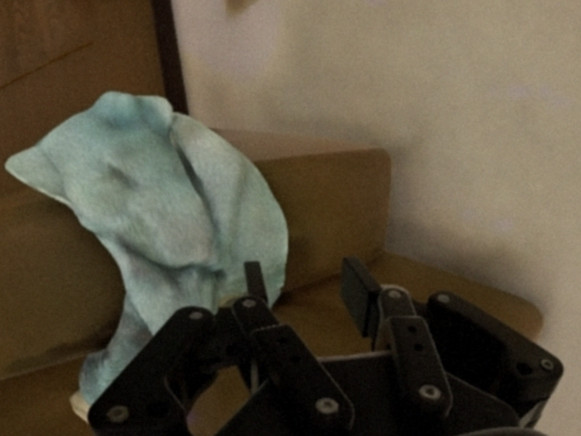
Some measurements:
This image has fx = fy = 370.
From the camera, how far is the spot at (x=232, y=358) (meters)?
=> 0.119
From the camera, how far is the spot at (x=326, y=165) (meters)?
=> 0.274
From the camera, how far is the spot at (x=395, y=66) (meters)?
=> 0.350
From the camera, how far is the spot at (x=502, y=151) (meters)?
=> 0.285
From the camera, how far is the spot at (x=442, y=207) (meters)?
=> 0.353
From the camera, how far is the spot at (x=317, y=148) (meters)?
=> 0.305
